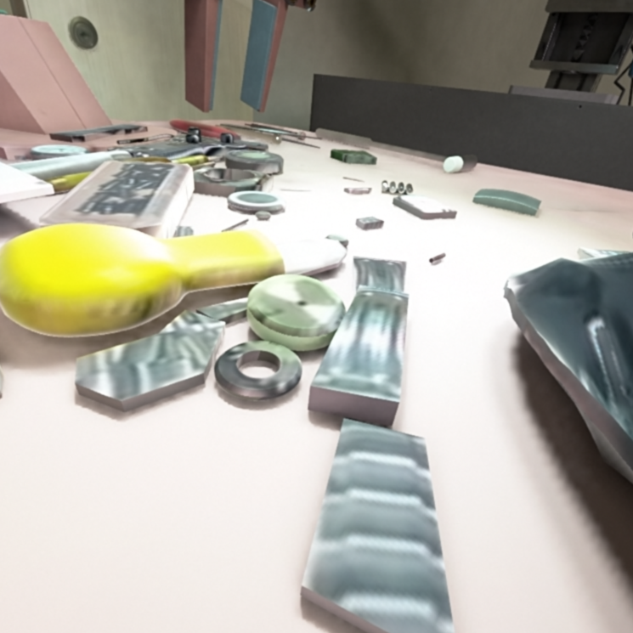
Measured from the camera, the silver watch bracelet at <402, 606> is 0.04m away.
The dark grey ring at <223, 370> sits 0.06m from the camera.
Depth comparison of the surface at <126, 90> and the surface at <201, 165>: the farther is the surface at <126, 90>.
In the comparison between the surface at <159, 388> and the surface at <623, 165>, the closer to the camera is the surface at <159, 388>.
Going straight from the silver watch bracelet at <402, 606> to the surface at <137, 63> covers 0.56m.
Seen from the camera, the surface at <137, 63> lies at a depth of 0.45m.
